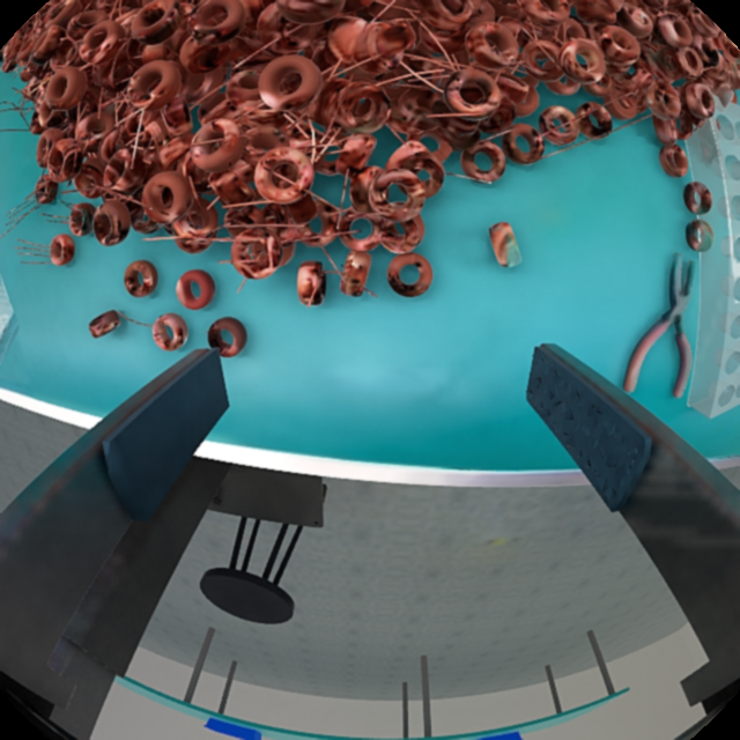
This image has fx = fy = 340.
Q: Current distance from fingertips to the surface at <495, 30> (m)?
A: 0.174 m
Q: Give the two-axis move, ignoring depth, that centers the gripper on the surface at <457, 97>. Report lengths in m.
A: right: 0.037 m / up: 0.109 m
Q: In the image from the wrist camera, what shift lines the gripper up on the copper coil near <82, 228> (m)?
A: left: 0.218 m / up: 0.072 m
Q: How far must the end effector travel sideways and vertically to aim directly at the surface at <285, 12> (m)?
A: left: 0.033 m / up: 0.134 m
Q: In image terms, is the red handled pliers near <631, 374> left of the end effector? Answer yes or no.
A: no
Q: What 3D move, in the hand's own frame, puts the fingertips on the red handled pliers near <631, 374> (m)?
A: right: 0.199 m / down: 0.042 m / forward: 0.102 m
